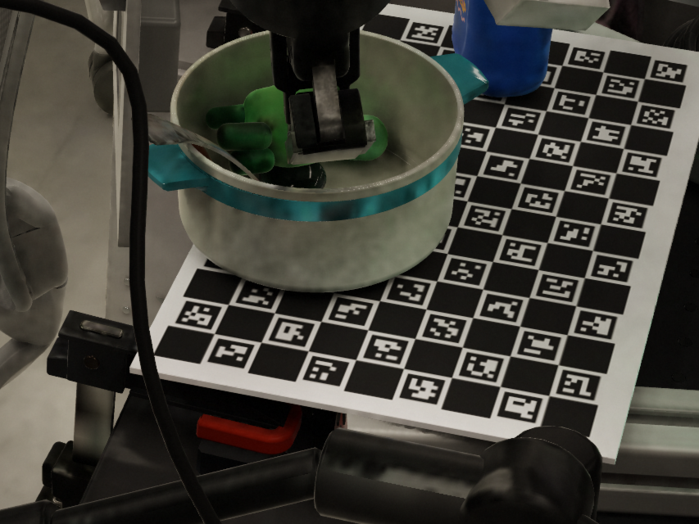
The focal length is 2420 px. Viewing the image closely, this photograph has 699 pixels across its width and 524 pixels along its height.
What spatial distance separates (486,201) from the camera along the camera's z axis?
108.5 cm

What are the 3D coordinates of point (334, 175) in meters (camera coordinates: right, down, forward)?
(-0.007, -0.039, 1.089)

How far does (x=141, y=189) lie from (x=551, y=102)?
1.666ft

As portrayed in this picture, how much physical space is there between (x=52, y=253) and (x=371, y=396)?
1.361 feet

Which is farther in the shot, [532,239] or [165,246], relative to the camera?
[165,246]

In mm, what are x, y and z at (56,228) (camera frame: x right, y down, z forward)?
(-161, -18, 1331)

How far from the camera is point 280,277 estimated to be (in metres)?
1.017

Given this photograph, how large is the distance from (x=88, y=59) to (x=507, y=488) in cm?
187.0

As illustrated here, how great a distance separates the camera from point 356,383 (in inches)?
38.76

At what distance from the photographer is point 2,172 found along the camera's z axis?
1.257 m

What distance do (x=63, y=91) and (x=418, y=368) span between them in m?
1.598

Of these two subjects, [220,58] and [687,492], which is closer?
[687,492]

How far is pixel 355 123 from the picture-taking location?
36.69 inches

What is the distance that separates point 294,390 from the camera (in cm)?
98.0

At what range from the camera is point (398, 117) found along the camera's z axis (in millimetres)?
1093

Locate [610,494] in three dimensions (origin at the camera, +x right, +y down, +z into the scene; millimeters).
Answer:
(107, 96, 993)

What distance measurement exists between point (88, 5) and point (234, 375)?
1.535 meters

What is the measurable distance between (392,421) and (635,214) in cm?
17.7

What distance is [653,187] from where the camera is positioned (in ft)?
3.597

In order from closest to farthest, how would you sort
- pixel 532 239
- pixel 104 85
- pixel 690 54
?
1. pixel 532 239
2. pixel 690 54
3. pixel 104 85

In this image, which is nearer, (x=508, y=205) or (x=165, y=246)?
(x=508, y=205)

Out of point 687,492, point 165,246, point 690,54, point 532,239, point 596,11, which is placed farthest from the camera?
point 165,246

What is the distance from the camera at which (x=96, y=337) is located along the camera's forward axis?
3.304 ft
